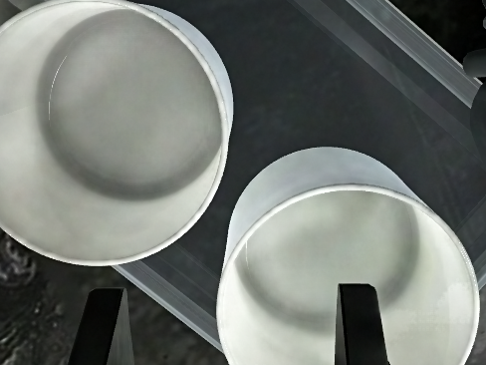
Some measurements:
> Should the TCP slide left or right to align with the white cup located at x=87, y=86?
left
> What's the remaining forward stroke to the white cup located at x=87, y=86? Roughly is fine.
0.17 m
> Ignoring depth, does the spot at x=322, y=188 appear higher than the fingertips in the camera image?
yes
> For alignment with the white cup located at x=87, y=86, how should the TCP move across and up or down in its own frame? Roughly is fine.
0.06 m to the left, 0.02 m down
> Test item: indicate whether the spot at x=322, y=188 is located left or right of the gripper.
right
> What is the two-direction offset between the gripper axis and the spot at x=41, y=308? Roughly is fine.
0.09 m to the left, 0.11 m down
